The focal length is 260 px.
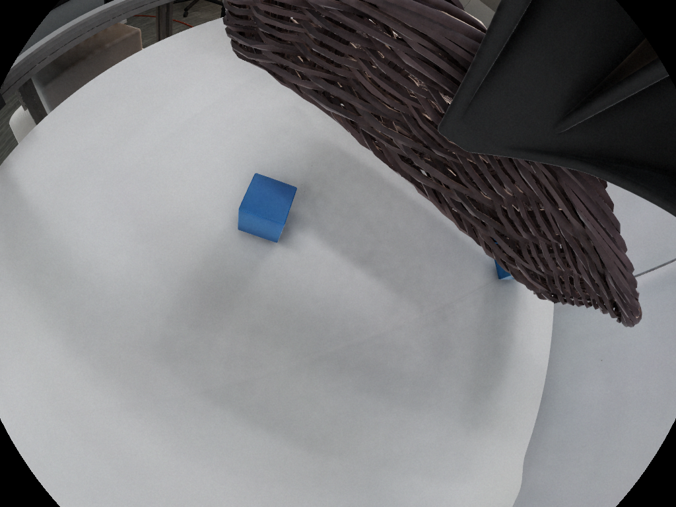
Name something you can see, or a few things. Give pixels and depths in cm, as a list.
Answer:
- small blue block (273, 212): 14.8 cm

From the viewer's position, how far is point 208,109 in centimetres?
18.9

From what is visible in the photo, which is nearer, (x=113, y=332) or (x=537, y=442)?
(x=113, y=332)

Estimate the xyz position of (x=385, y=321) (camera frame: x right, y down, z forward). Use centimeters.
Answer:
(3.5, 4.9, 18.3)

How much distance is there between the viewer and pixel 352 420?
0.489 ft

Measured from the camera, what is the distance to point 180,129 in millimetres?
172

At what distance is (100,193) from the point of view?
13.2 centimetres

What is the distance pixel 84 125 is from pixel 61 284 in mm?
152

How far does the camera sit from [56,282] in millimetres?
101

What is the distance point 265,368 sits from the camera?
143mm

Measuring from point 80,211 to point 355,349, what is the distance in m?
0.228

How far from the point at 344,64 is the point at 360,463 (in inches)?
8.70

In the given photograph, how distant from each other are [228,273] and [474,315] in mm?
214

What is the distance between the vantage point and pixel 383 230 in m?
0.210

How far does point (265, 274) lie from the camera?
16.3 cm

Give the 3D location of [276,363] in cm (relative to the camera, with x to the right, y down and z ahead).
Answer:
(-3.7, 6.7, 14.6)

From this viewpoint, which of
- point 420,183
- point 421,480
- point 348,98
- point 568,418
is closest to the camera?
point 348,98
